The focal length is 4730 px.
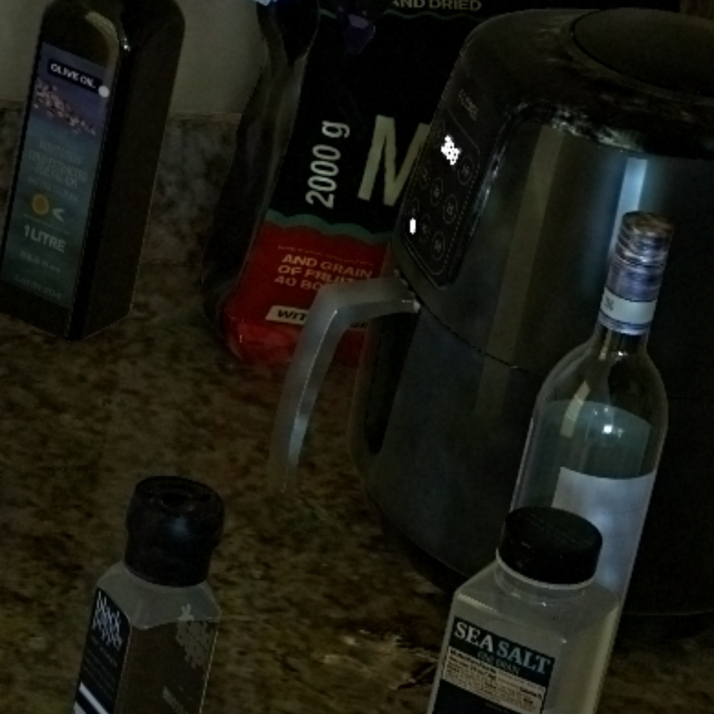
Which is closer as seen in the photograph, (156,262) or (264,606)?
(264,606)

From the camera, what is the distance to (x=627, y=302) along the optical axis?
8.586 feet

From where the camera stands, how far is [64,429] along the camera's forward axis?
293.7 cm

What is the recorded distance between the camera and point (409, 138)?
3.031 meters

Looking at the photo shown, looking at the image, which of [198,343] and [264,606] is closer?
[264,606]

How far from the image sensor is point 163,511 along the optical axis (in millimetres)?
2499

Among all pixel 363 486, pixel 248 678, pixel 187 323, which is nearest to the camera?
pixel 248 678

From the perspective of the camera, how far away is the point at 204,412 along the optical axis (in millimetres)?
2996

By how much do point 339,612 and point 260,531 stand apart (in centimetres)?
9.8

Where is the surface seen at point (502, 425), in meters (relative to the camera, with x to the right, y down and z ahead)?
(0.085, 0.040, 2.751)

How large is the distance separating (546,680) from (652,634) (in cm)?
27.9

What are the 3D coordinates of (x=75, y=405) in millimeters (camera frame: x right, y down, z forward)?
(-176, 30, 2969)

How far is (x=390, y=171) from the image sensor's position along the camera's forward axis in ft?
9.944

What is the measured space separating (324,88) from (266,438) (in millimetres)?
227

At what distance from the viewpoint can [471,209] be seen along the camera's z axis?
9.020ft

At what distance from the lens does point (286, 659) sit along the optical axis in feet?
8.948

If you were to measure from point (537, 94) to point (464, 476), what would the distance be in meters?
0.231
